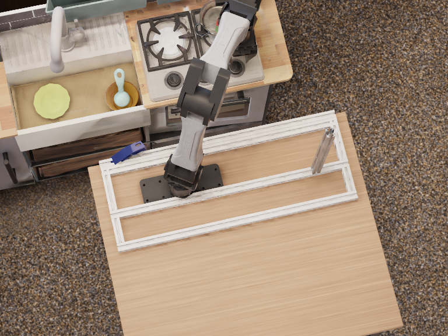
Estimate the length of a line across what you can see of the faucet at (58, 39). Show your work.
Physical size: about 16.0 cm
Opposite edges: (56, 73), (60, 7)
Size in pixels = sqrt((60 - 56)^2 + (73 - 7)^2) = 66 px
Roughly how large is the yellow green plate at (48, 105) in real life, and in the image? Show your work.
Physical size: about 9.5 cm
Opposite edges: (40, 115), (62, 86)
Size in pixels = sqrt((62 - 40)^2 + (115 - 86)^2) = 36 px
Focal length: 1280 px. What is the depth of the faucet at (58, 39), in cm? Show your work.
Depth = focal length * physical size / size in pixels = 1280 * 16.0 / 66 = 310.3 cm
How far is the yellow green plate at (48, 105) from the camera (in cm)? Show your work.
Depth = focal length * physical size / size in pixels = 1280 * 9.5 / 36 = 337.8 cm
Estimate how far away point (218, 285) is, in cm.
309.6
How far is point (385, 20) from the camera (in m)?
3.859
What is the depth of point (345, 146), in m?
3.198
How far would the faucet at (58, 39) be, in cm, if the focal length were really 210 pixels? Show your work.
Depth = focal length * physical size / size in pixels = 210 * 16.0 / 66 = 50.9 cm
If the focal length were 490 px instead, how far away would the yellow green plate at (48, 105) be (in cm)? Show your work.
Depth = focal length * physical size / size in pixels = 490 * 9.5 / 36 = 129.3 cm
